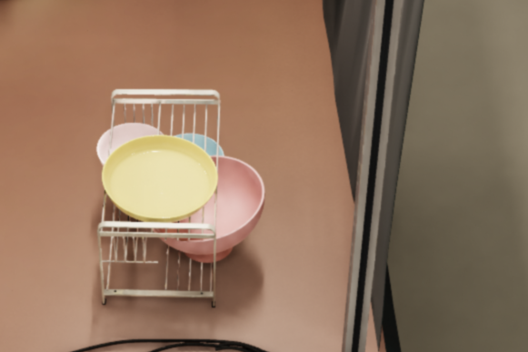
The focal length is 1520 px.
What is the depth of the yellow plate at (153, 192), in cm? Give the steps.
Real span ≈ 18.4 cm
Opposite edges: (102, 178), (218, 178)
Span in the image = 218 - 102 = 116 px
Depth = focal length * real span / span in the image = 1520 * 18.4 / 116 = 241.1 cm
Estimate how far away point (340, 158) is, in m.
2.682
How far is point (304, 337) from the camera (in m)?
2.416
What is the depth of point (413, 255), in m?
3.479
